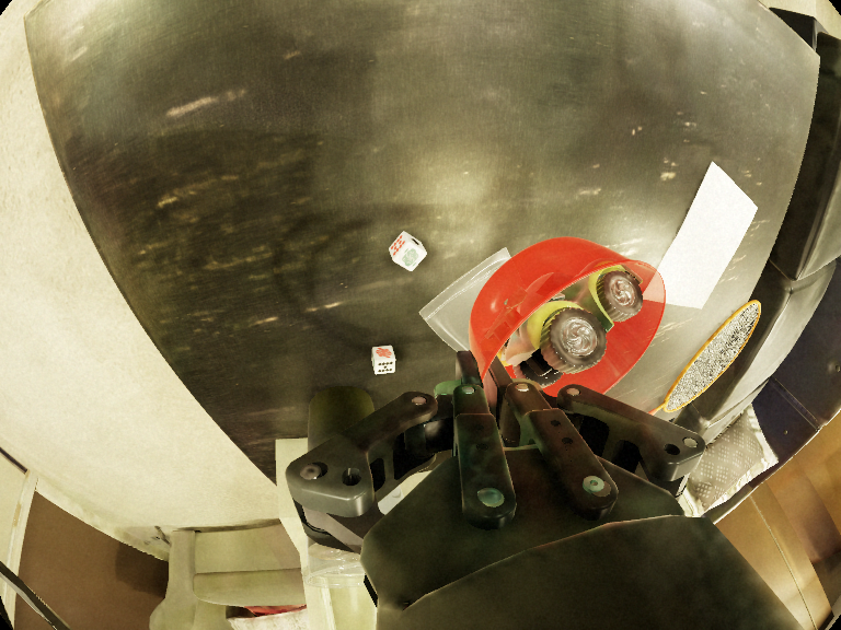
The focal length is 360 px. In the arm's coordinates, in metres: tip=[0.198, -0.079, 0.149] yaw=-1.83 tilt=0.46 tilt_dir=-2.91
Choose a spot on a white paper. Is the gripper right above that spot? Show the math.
White paper: at (710, 214)
Where the gripper would land: (425, 267)
Gap right in the image ≈ 0.311 m
Gap up in the image ≈ 0.036 m
Image right, in the arm's axes = (cos(yaw), sin(yaw)) = (cos(-1.83), sin(-1.83)) = (-0.256, -0.967)
Image up, in the arm's axes = (-sin(yaw), cos(yaw)) = (0.967, -0.256)
Move = gap right × image right + gap up × image up = 0.311 × (-0.256, -0.967) + 0.036 × (0.967, -0.256) = (-0.045, -0.310) m
Target = tip + move = (0.198, -0.079) + (-0.045, -0.310) = (0.153, -0.389) m
Length of the move = √((-0.045)² + (-0.310)²) = 0.313 m
Lined up (within 0.02 m)? 0.313 ≥ 0.02, so no
